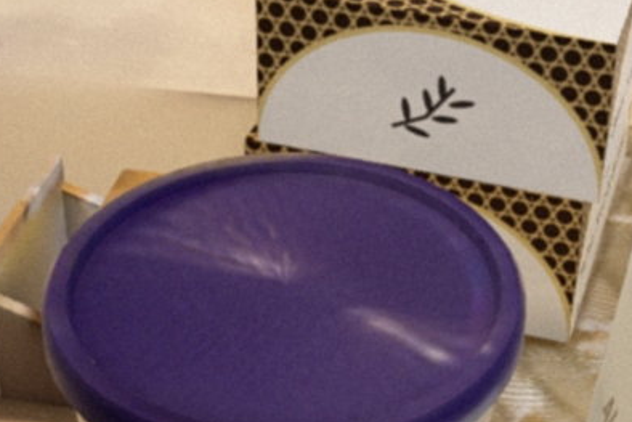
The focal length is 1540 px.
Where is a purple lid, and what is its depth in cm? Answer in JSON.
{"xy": [379, 299], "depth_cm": 67.3}
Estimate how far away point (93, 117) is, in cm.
115.5
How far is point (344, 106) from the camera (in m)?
0.898
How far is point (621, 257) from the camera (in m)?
1.010
